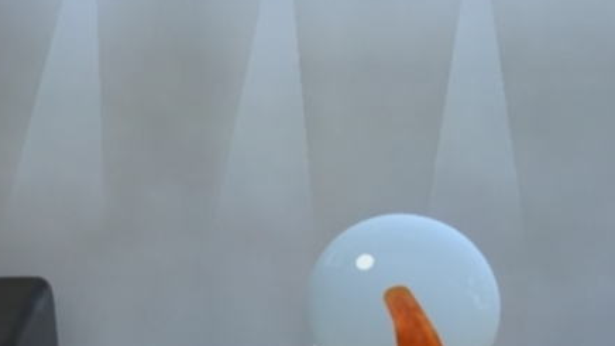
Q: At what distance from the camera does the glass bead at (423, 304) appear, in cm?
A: 15.1 cm
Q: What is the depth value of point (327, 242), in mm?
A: 163 mm
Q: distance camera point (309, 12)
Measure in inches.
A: 6.8 in
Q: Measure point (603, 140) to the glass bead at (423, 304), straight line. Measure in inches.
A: 1.1 in
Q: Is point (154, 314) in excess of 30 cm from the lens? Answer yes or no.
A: no
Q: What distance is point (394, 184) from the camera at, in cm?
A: 16.5 cm
